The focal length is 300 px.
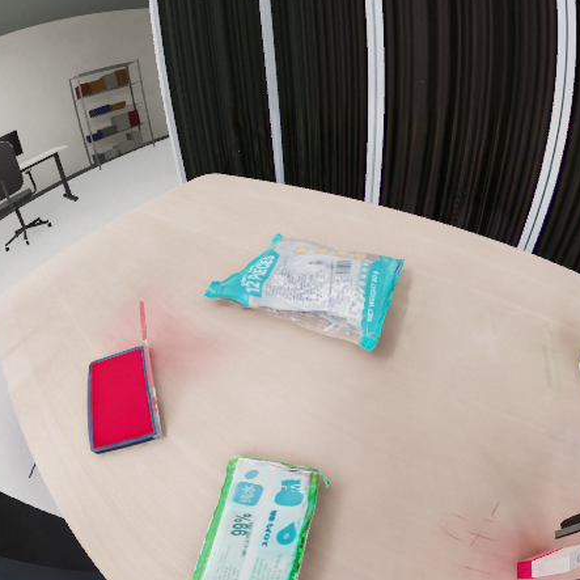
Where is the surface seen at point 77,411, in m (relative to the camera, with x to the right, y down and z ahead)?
(-0.238, 0.142, 0.261)

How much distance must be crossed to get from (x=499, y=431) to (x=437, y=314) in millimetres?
167

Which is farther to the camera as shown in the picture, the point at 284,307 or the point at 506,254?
the point at 506,254

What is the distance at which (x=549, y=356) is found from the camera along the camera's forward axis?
272 mm

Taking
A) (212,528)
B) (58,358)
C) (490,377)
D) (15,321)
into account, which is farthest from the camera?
(15,321)

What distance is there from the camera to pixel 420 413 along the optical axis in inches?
9.99

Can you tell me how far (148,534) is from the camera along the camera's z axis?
0.567 ft

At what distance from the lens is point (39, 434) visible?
0.758 feet

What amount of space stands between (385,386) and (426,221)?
374 mm

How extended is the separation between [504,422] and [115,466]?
38.2cm

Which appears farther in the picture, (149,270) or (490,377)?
(149,270)

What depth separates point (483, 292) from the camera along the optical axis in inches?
14.55

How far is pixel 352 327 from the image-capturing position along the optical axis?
1.040ft

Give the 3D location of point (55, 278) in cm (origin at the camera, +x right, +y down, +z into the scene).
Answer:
(-46.2, -1.8, 46.5)

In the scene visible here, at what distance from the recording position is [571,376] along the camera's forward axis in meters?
0.243

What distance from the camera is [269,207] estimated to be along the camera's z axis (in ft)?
1.980

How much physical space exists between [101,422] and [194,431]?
0.340ft
